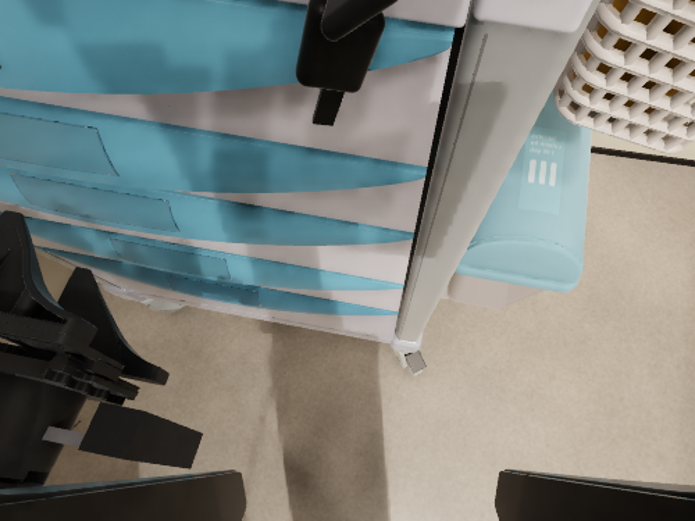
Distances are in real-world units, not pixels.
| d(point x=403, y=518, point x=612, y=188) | 929 millimetres. |
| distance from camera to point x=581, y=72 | 252 millimetres. |
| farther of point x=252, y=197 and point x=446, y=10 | Point x=252, y=197. |
